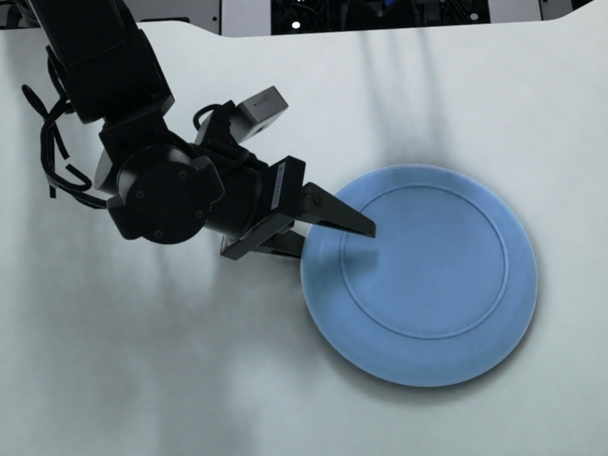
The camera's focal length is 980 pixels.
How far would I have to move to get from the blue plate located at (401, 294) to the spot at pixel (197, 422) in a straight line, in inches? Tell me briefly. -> Best guess: 7.5 in.
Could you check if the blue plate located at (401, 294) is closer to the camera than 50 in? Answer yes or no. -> yes
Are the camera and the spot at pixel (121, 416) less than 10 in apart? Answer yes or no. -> no
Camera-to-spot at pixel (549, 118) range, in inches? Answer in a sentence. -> I'd estimate 34.6 in.
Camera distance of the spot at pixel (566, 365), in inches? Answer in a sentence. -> The spot at pixel (566, 365) sits about 30.7 in away.
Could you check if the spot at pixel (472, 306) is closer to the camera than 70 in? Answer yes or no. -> yes
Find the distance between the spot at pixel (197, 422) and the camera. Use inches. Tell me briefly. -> Around 30.6 in.
